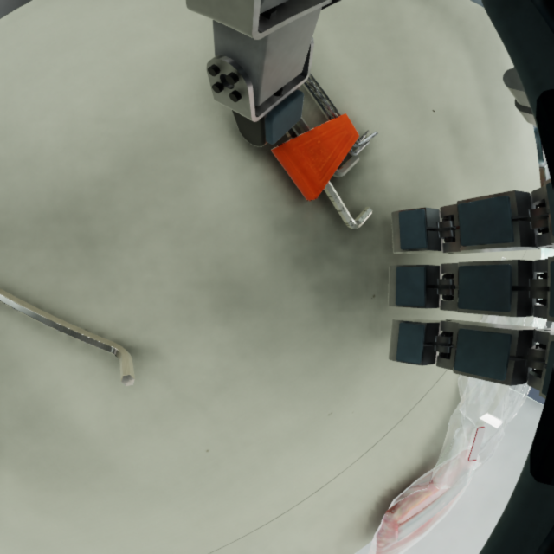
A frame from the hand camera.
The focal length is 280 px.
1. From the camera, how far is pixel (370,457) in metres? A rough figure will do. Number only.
0.24
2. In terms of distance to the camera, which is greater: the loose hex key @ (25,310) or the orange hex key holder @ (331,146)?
orange hex key holder
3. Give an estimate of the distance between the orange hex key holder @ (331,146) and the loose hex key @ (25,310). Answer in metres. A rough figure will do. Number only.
0.16
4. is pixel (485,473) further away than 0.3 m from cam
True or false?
True.
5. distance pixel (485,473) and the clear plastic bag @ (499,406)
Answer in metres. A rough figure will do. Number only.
0.57
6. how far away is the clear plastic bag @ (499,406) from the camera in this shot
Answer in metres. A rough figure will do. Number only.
0.26
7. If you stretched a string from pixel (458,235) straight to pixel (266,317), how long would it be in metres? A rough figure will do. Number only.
0.11
